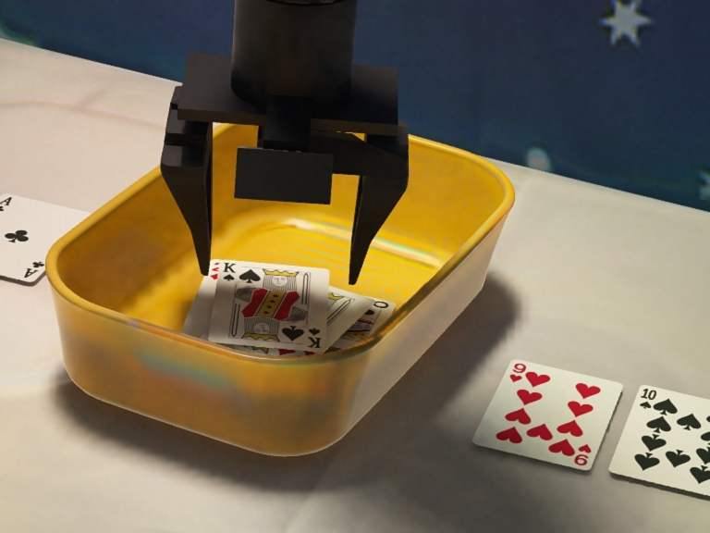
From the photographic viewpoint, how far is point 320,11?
1.023m

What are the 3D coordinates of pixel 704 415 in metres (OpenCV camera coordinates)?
(0.169, 0.072, 1.090)

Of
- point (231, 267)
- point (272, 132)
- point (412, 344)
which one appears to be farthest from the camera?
point (231, 267)

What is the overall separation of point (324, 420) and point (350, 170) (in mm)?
123

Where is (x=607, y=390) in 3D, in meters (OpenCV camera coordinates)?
(0.124, 0.060, 1.104)

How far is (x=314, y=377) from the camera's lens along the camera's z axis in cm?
98.8

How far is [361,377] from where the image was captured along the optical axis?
101.0 centimetres

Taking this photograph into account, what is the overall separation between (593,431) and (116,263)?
246mm

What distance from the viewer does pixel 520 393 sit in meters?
1.093

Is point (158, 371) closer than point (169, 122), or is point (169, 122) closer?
point (158, 371)

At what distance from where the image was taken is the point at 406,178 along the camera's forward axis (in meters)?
1.059

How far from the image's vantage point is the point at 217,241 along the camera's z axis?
1.192m

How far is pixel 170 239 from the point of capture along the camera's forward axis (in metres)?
1.152

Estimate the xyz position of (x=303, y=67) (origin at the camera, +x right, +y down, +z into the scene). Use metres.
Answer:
(-0.024, -0.091, 1.034)

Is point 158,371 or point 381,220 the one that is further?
point 381,220

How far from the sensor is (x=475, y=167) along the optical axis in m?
1.181

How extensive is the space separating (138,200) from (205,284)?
0.062 m

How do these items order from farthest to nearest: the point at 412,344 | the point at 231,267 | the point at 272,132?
the point at 231,267, the point at 412,344, the point at 272,132

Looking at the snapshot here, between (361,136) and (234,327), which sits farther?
(361,136)

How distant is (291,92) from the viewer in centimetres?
104.0

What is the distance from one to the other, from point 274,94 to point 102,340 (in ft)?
0.445

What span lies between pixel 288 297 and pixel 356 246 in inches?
2.32

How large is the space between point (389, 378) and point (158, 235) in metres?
0.157
